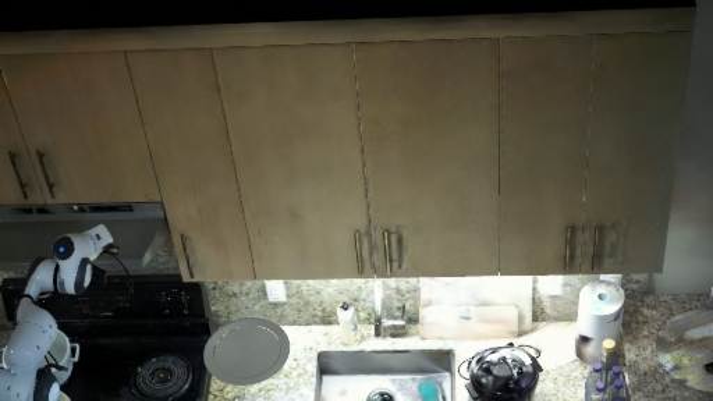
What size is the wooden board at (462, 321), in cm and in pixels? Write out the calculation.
Real size ≈ 36.8 cm
Edges: (419, 322), (517, 320)
Size in pixels = √((517 − 419)² + (322 − 320)²) = 98 px
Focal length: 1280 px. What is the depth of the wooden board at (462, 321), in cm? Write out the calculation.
Depth = focal length × real size / size in pixels = 1280 × 36.8 / 98 = 480.7 cm
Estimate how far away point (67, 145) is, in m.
3.97
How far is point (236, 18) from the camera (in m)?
3.63
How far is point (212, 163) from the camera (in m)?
4.00
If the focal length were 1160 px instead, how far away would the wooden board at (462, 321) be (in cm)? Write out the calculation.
Depth = focal length × real size / size in pixels = 1160 × 36.8 / 98 = 435.6 cm
